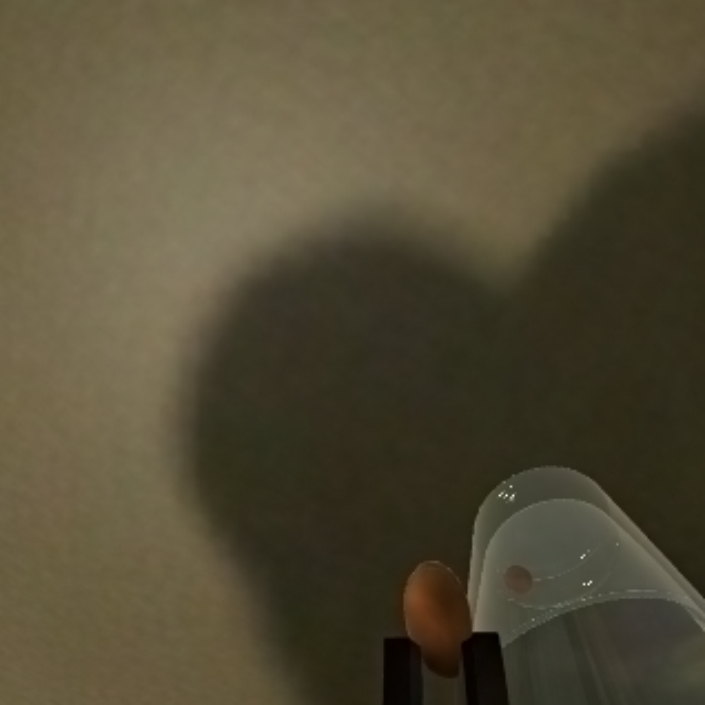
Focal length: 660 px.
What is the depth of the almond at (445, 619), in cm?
11.0
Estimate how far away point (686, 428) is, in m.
0.22
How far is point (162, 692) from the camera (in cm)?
26.5
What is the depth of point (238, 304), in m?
0.20
